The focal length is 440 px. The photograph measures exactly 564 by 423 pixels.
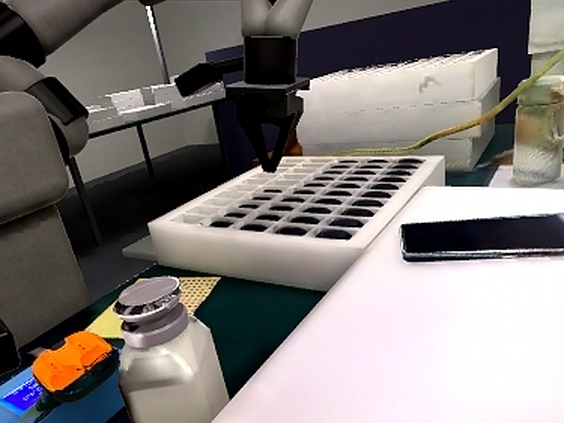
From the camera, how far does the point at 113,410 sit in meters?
0.354

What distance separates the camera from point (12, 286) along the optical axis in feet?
1.643

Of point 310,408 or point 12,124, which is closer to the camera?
point 310,408

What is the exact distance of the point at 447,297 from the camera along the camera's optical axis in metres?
0.360

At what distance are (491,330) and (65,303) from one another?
0.499m

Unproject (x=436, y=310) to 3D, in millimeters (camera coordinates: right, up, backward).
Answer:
(119, -78, -344)

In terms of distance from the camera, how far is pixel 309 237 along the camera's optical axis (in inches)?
20.16

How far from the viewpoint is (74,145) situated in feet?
1.942

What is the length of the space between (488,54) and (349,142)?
0.997 ft

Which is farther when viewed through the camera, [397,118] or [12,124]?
[397,118]

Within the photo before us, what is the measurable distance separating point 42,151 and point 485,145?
0.856m

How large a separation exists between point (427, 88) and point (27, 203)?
0.686m

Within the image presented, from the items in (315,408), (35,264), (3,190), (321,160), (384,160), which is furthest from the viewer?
(321,160)

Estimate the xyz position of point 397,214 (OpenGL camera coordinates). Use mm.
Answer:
(140, -6, -553)

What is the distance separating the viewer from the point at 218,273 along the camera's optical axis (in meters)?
0.588

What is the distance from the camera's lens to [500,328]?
1.028ft

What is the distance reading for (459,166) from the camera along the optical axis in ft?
2.832
